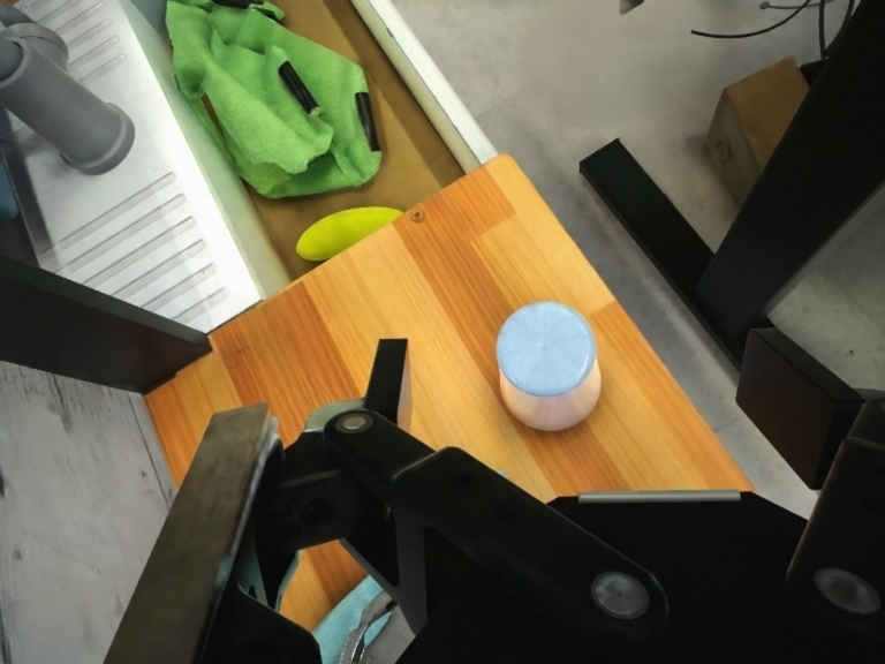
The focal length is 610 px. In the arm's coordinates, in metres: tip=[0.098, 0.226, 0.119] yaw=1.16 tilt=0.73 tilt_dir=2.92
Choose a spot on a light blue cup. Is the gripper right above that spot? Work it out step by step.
Light blue cup: pixel (542, 354)
Spot straight below the gripper: (566, 387)
Offset right in the image ≈ -0.009 m
Offset up in the image ≈ 0.013 m
Image right, in the arm's axes = (cos(yaw), sin(yaw)) = (cos(1.16), sin(1.16)) = (0.399, 0.917)
Image up, in the arm's axes = (-sin(yaw), cos(yaw)) = (-0.917, 0.399)
Move = offset right × image right + offset up × image up = -0.009 × (0.399, 0.917) + 0.013 × (-0.917, 0.399) = (-0.016, -0.003) m
New position = tip + move = (0.098, 0.226) + (-0.016, -0.003) = (0.082, 0.223) m
Distance to move = √((-0.016)² + (-0.003)²) = 0.016 m
Lined up (within 0.02 m)? 0.016 < 0.02, so yes
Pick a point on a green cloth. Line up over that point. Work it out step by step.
Green cloth: pixel (254, 88)
Spot straight below the gripper: (566, 387)
Offset right in the image ≈ -0.219 m
Offset up in the image ≈ 0.279 m
Image right, in the arm's axes = (cos(yaw), sin(yaw)) = (cos(1.16), sin(1.16)) = (0.399, 0.917)
Image up, in the arm's axes = (-sin(yaw), cos(yaw)) = (-0.917, 0.399)
Move = offset right × image right + offset up × image up = -0.219 × (0.399, 0.917) + 0.279 × (-0.917, 0.399) = (-0.343, -0.090) m
New position = tip + move = (0.098, 0.226) + (-0.343, -0.090) = (-0.245, 0.136) m
Distance to move = √((-0.343)² + (-0.090)²) = 0.355 m
Lined up already (within 0.02 m)? 0.355 ≥ 0.02, so no
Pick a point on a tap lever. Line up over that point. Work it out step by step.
Tap lever: pixel (12, 20)
Spot straight below the gripper: (566, 387)
Offset right in the image ≈ -0.306 m
Offset up in the image ≈ 0.243 m
Image right, in the arm's axes = (cos(yaw), sin(yaw)) = (cos(1.16), sin(1.16)) = (0.399, 0.917)
Image up, in the arm's axes = (-sin(yaw), cos(yaw)) = (-0.917, 0.399)
Move = offset right × image right + offset up × image up = -0.306 × (0.399, 0.917) + 0.243 × (-0.917, 0.399) = (-0.345, -0.184) m
New position = tip + move = (0.098, 0.226) + (-0.345, -0.184) = (-0.247, 0.042) m
Distance to move = √((-0.345)² + (-0.184)²) = 0.391 m
Lined up already (within 0.02 m)? 0.391 ≥ 0.02, so no
